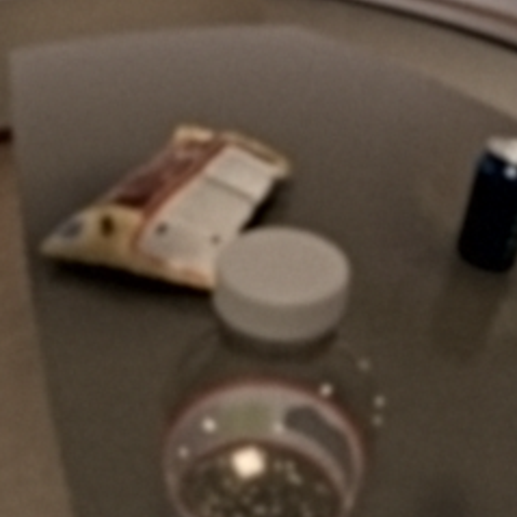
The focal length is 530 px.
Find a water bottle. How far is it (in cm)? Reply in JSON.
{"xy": [277, 448], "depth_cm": 11.6}
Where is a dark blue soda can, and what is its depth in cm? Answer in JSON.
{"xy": [509, 169], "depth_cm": 41.5}
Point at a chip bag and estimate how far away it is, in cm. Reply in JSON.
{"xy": [139, 228], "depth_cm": 43.9}
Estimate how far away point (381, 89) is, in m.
1.016
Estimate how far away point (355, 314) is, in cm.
43.0
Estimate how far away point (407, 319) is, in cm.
42.8
